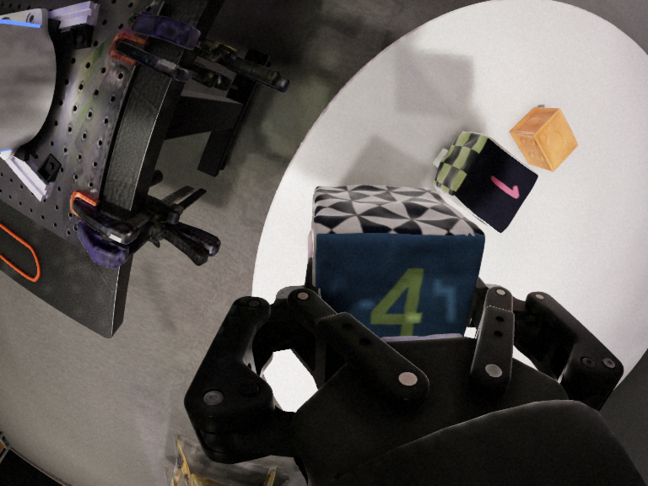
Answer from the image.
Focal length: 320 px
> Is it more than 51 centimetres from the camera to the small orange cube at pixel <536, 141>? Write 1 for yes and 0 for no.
0
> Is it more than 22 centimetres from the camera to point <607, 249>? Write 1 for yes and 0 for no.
1
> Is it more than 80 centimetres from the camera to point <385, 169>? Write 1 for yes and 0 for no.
0
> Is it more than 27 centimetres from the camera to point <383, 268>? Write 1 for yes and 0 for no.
0
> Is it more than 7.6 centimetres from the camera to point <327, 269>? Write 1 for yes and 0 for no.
1
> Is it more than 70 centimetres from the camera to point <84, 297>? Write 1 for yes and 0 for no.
0
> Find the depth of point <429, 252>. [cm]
12.4
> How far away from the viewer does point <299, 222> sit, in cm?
37.4
